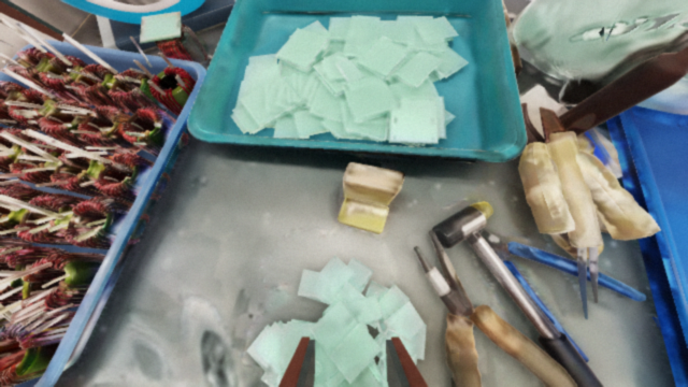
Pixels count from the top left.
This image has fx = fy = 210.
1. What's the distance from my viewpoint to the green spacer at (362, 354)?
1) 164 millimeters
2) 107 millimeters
1)
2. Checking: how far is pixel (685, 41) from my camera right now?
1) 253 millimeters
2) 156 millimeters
2)
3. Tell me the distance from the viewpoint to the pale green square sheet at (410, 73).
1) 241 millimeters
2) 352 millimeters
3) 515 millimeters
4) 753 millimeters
1)
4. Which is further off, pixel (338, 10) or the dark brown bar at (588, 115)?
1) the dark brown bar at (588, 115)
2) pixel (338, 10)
2)
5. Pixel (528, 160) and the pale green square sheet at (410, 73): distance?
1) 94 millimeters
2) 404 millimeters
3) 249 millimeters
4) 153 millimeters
4)
